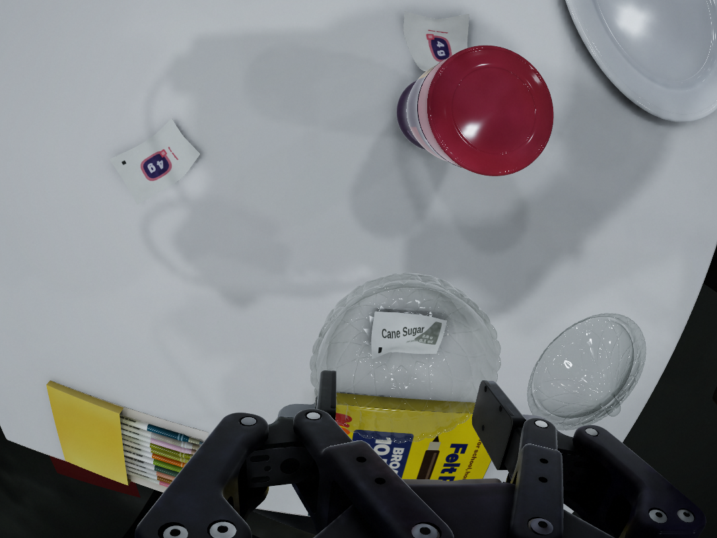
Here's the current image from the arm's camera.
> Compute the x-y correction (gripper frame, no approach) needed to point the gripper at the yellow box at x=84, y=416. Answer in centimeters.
It's 29.0 cm to the left and 11.7 cm down.
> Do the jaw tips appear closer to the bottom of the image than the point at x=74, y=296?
Yes.
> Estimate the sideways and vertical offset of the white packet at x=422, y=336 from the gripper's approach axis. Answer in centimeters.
The in-plane displacement from the gripper axis to the white packet at x=422, y=336 amounts to 3.2 cm to the right and 1.6 cm down.
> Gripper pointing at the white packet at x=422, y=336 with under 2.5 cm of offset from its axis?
no
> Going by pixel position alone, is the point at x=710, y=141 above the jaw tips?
Yes.
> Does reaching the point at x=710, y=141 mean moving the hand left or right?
The point at x=710, y=141? right.
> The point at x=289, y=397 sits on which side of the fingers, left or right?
Left, I think.
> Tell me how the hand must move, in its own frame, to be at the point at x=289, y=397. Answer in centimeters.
Using the gripper's own axes, the move from the fingertips to the point at x=289, y=397 is 7.1 cm to the left, 8.0 cm down and 15.0 cm forward.
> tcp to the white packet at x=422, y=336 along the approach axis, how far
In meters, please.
0.122 m forward.
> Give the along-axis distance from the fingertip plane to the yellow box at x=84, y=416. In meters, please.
The yellow box at x=84, y=416: 0.154 m.
